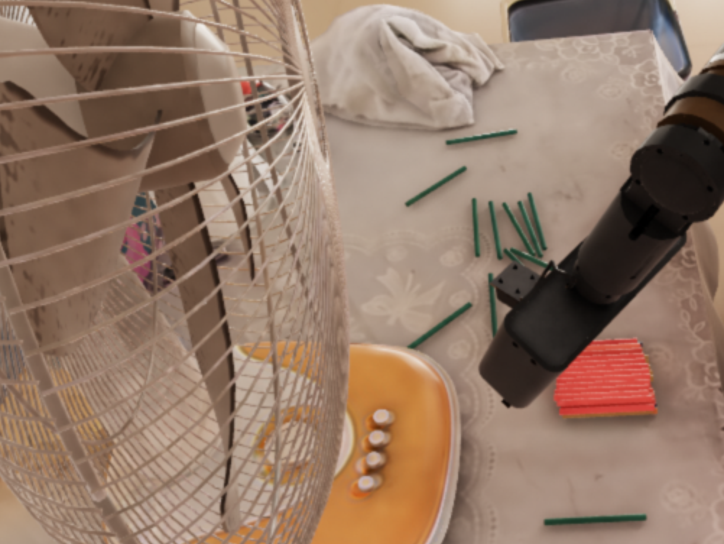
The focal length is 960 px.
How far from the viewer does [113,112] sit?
0.451 metres

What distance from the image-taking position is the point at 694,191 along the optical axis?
45.4 centimetres

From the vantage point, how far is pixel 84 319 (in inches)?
14.35

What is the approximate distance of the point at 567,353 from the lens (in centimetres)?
56.4

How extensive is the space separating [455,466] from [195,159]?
0.349m

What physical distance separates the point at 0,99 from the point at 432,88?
0.750 m

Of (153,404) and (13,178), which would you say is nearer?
(13,178)

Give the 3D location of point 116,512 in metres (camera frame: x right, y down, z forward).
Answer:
(-0.073, 0.073, 0.301)

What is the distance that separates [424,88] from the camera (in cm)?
100.7

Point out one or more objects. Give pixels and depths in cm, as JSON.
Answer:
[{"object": "table fan", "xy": [62, 130], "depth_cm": 32.1}, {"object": "grey towel", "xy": [362, 55], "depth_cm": 106.0}]

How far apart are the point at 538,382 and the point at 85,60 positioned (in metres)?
0.312

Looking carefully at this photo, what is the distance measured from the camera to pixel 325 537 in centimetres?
66.9

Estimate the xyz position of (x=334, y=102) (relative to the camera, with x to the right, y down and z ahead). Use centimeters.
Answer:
(-2.7, -18.4, 105.8)

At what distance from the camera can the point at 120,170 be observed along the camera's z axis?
0.368 meters

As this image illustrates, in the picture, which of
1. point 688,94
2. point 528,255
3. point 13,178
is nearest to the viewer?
point 13,178

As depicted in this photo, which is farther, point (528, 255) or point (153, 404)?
point (528, 255)

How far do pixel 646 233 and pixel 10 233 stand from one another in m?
0.319

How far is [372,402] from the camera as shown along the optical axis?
2.412 feet
